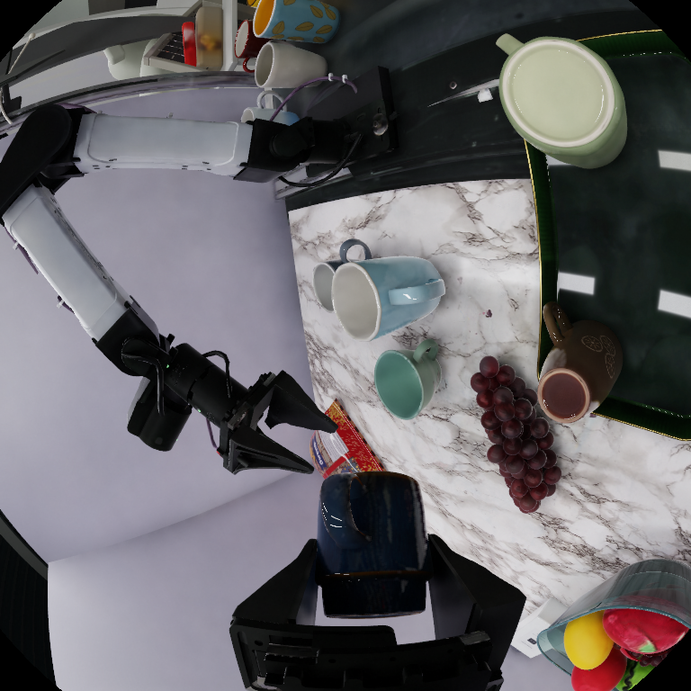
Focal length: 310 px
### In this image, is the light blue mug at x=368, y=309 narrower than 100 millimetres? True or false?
true

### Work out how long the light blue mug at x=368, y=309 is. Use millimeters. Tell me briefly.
Probably 124 millimetres.

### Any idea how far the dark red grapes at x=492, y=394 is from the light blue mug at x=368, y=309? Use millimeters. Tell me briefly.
170 millimetres

